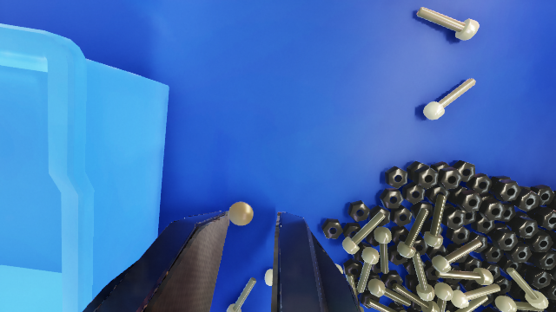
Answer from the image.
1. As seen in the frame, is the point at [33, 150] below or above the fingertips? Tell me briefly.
In the frame, the point at [33, 150] is above the fingertips.
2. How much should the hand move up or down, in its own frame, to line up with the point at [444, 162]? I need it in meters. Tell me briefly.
It's 0.020 m up in the gripper's frame.
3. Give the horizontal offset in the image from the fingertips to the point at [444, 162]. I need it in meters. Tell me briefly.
About 0.074 m right.
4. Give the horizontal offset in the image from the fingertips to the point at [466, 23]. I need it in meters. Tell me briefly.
About 0.073 m right.
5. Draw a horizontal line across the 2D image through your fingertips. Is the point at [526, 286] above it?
No.
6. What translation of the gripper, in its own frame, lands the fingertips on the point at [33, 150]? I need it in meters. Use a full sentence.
It's 0.082 m left, 0.025 m up and 0.008 m forward in the gripper's frame.
